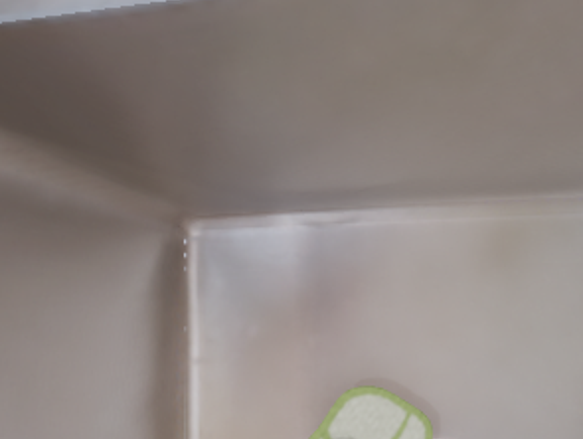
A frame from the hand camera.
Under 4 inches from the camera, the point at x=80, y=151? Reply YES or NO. NO.
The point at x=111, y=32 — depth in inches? About 4.1 inches.
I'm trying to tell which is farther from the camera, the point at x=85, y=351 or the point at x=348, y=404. The point at x=348, y=404.
